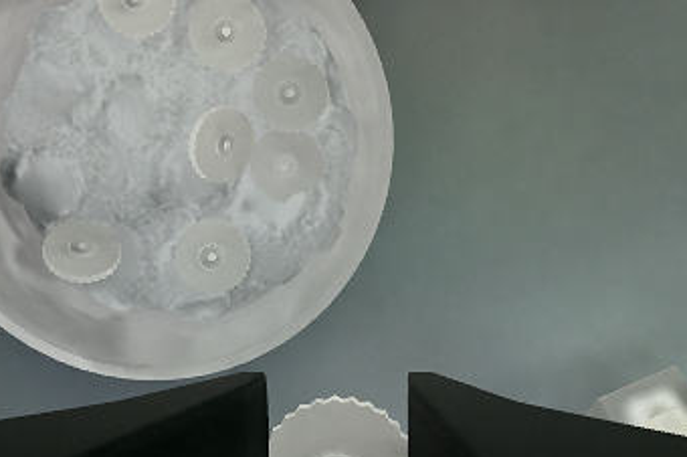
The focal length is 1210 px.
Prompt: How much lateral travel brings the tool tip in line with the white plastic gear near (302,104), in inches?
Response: Left 0.5 inches.

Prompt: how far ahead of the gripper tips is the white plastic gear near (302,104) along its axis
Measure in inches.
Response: 5.5 inches.

